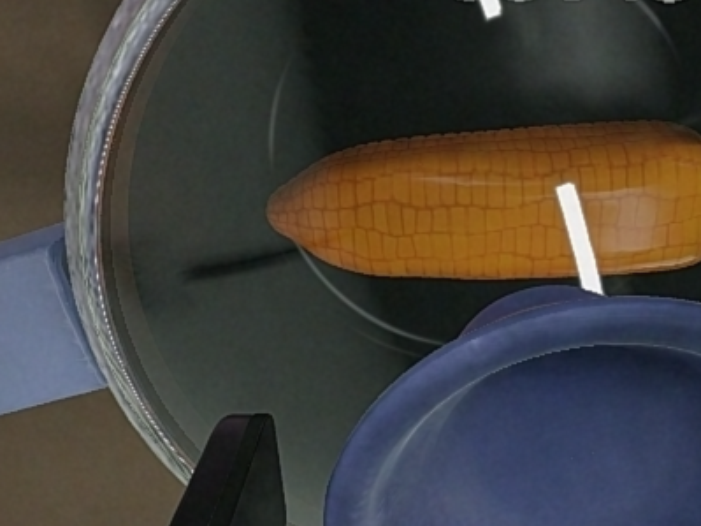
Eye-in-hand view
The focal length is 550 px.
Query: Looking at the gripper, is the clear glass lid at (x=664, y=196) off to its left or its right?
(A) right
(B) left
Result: (A)
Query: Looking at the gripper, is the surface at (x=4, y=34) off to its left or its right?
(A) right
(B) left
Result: (B)
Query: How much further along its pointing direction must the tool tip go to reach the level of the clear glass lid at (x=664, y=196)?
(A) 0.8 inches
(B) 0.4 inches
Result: (B)
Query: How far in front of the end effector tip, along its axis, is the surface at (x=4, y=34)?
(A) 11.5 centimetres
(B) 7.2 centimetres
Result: (A)
